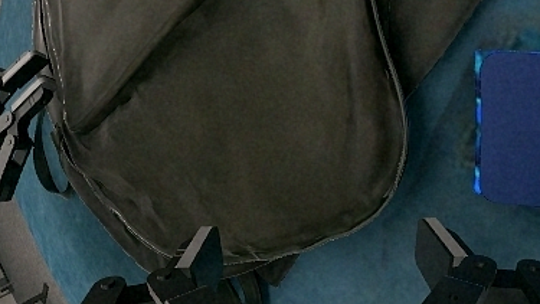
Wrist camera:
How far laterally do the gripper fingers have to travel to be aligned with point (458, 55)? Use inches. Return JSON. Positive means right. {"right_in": 2.7}
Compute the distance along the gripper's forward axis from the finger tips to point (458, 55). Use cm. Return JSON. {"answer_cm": 2.6}
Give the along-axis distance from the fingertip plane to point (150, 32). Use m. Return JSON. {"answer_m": 0.055}
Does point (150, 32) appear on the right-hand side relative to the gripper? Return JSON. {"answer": false}
